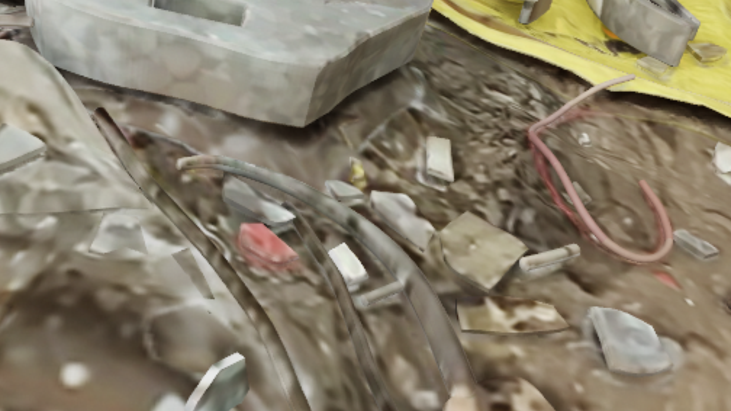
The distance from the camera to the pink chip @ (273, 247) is 9.1 inches.
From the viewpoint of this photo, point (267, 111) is 9.8 inches away.
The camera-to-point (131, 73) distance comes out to 9.5 inches.
